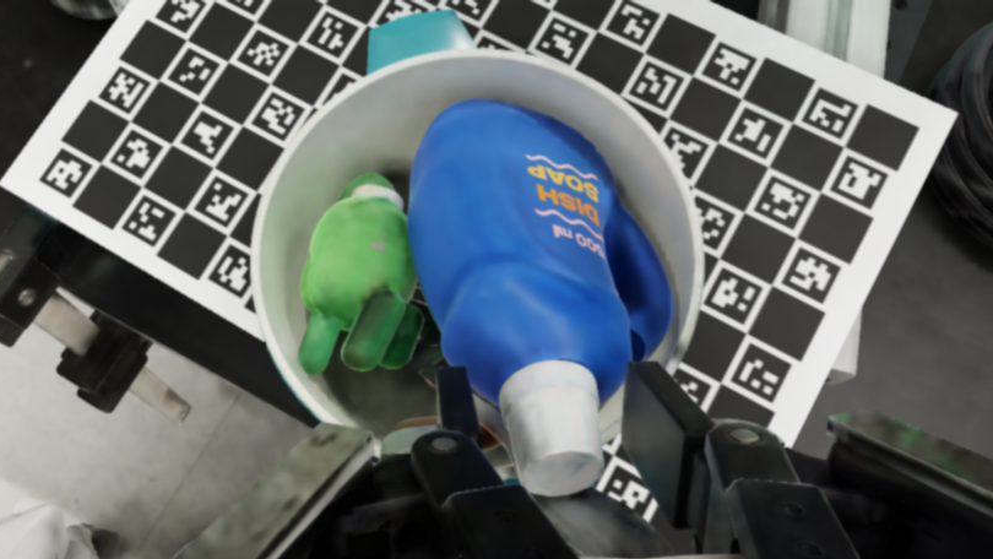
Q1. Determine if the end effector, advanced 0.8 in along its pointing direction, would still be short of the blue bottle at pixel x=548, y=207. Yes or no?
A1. Yes

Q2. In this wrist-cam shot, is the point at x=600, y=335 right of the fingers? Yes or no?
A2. Yes

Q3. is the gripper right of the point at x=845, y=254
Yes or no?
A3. No

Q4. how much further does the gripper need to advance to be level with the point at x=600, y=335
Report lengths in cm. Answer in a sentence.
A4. To be level with the point at x=600, y=335, the gripper must still advance 0.6 cm.

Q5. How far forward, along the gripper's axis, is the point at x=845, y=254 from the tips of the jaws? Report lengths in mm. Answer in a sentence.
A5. The fingertips would draw even with the point at x=845, y=254 after a forward move of 94 mm.

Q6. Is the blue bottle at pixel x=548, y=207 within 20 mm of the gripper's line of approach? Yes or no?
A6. No

